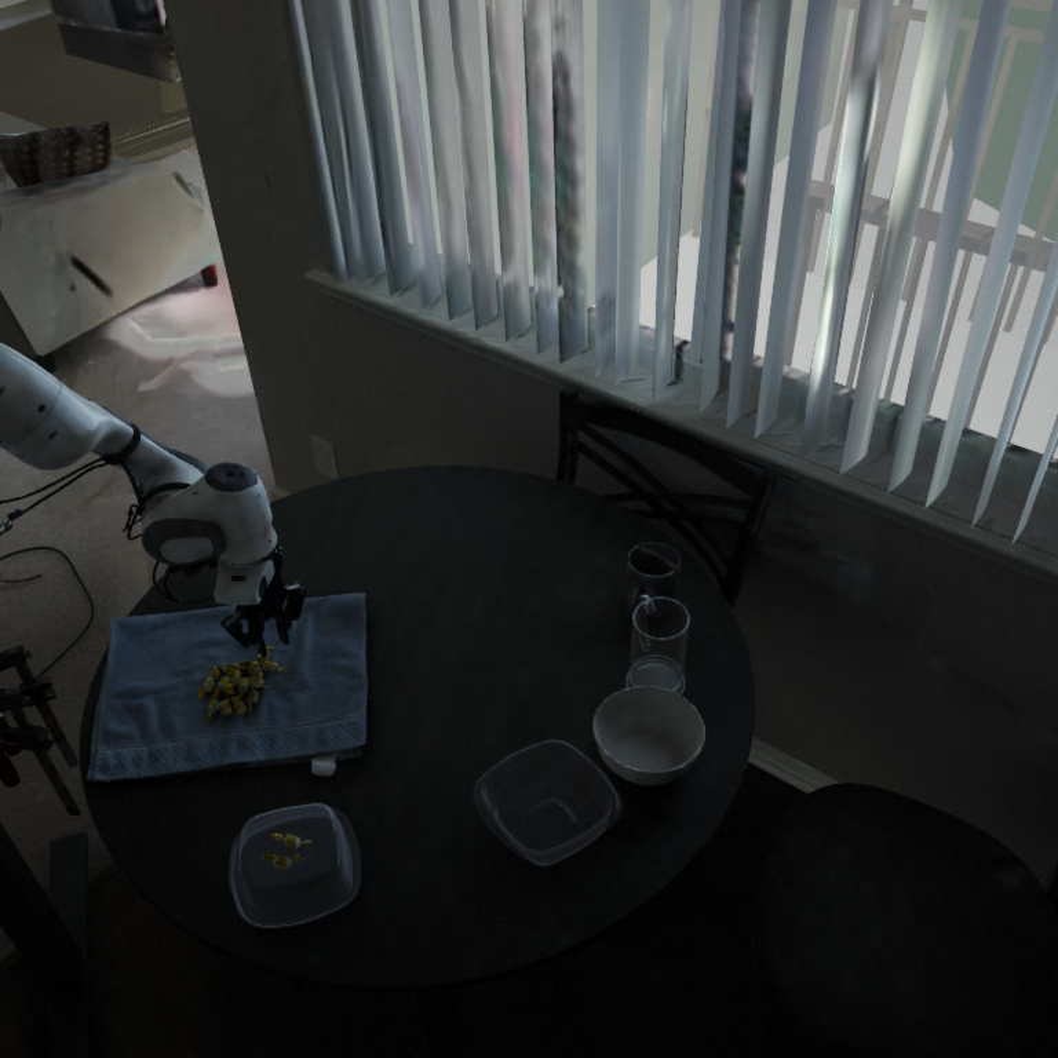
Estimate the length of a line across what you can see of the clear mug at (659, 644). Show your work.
Actual size ≈ 8.2 cm
Opposite edges: (631, 641), (685, 647)
Size in the image = √((685 − 631)² + (647 − 641)²) = 54 px
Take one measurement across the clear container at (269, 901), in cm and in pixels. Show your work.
Actual size ≈ 18.1 cm
Opposite edges: (228, 879), (360, 852)
Size in the image = √((360 − 228)² + (879 − 852)²) = 135 px
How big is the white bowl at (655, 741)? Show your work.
Actual size ≈ 16.0 cm
Opposite edges: (594, 735), (704, 735)
Size in the image = 704 − 594 = 110 px
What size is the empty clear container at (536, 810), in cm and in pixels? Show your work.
Actual size ≈ 18.0 cm
Opposite edges: (497, 837), (596, 763)
Size in the image = √((596 − 497)² + (837 − 763)²) = 124 px
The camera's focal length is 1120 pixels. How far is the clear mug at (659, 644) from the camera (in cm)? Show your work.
Depth = focal length × actual size ÷ size in the image = 1120 × 8.2 ÷ 54 = 170.1 cm
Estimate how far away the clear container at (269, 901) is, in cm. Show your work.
Depth = focal length × actual size ÷ size in the image = 1120 × 18.1 ÷ 135 = 150.2 cm
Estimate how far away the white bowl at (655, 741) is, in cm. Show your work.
Depth = focal length × actual size ÷ size in the image = 1120 × 16.0 ÷ 110 = 162.9 cm
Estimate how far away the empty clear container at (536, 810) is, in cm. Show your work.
Depth = focal length × actual size ÷ size in the image = 1120 × 18.0 ÷ 124 = 162.6 cm
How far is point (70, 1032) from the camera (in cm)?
212.9
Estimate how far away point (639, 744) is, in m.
1.692
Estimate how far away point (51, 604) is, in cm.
300.2
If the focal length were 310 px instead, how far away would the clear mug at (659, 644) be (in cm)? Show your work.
Depth = focal length × actual size ÷ size in the image = 310 × 8.2 ÷ 54 = 47.1 cm
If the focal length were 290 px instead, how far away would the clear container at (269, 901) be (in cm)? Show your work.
Depth = focal length × actual size ÷ size in the image = 290 × 18.1 ÷ 135 = 38.9 cm
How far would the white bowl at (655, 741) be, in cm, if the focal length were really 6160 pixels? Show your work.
Depth = focal length × actual size ÷ size in the image = 6160 × 16.0 ÷ 110 = 896.0 cm
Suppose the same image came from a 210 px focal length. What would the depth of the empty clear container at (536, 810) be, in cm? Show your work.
Depth = focal length × actual size ÷ size in the image = 210 × 18.0 ÷ 124 = 30.5 cm
